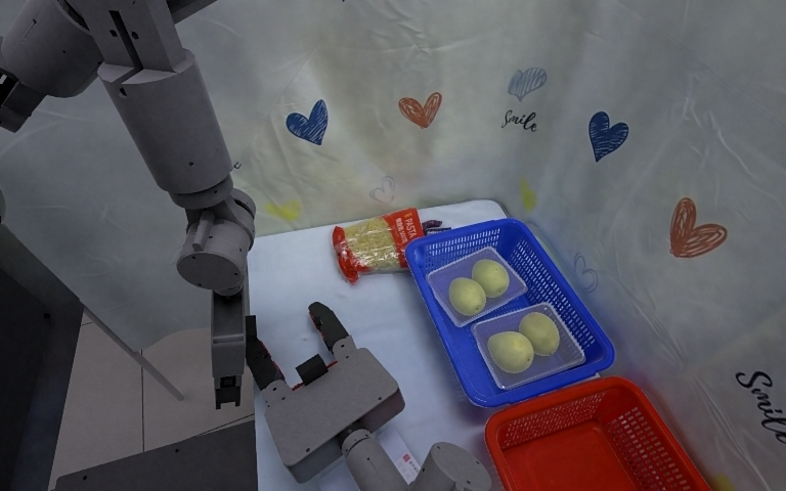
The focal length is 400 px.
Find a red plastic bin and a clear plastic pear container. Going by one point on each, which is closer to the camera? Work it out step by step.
Red plastic bin: pixel (530, 464), depth ~ 65.3 cm
Clear plastic pear container: pixel (449, 286), depth ~ 77.9 cm
Compare the depths: 65.3 < 77.9
Closer to the camera: red plastic bin
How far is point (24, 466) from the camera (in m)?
0.29
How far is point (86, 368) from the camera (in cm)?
150.3
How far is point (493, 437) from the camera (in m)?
0.58
